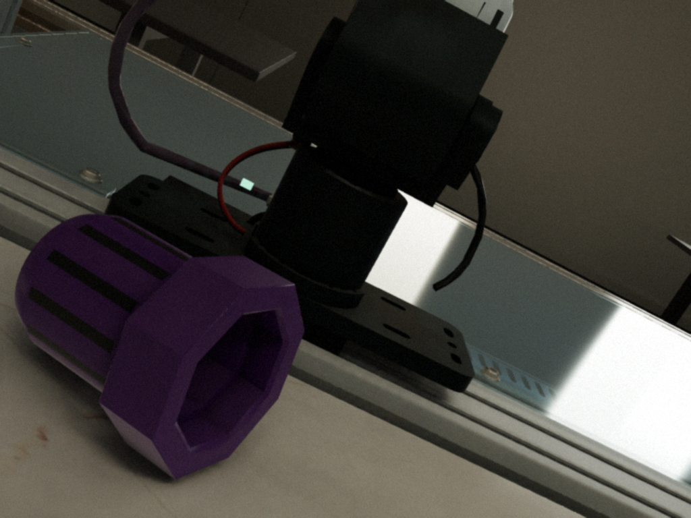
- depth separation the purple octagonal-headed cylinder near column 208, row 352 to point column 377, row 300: 16.0cm
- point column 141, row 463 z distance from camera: 24.3cm
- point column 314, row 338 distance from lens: 39.5cm
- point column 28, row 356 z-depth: 26.4cm
